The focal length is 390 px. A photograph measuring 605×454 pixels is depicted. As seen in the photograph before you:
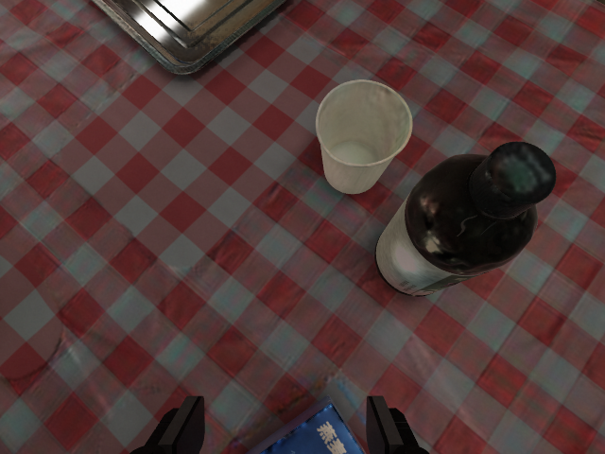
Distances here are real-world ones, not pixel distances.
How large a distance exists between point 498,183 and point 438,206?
39 mm

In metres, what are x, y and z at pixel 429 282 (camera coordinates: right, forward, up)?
(0.083, 0.254, -0.036)

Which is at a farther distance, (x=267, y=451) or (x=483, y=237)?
(x=267, y=451)

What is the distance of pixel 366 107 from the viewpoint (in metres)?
0.328

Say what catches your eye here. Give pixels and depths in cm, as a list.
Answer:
- white paper cup (356,147): 37.3 cm
- dark brown bottle (440,211): 19.5 cm

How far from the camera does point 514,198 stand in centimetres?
15.9

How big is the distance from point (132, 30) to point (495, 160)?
39.0 centimetres

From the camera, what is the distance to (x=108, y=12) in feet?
1.337

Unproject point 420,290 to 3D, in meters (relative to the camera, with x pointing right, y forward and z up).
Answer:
(0.088, 0.290, -0.048)

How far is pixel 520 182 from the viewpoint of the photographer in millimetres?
160

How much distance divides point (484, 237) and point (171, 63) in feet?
1.118

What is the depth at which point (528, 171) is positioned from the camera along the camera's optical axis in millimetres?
161

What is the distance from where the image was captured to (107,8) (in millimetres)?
409

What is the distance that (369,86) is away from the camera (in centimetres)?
30.6

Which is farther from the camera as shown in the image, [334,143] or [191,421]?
[334,143]

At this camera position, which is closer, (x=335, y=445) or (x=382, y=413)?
(x=382, y=413)

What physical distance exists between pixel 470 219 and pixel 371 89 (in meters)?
0.163

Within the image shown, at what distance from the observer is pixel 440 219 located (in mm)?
195
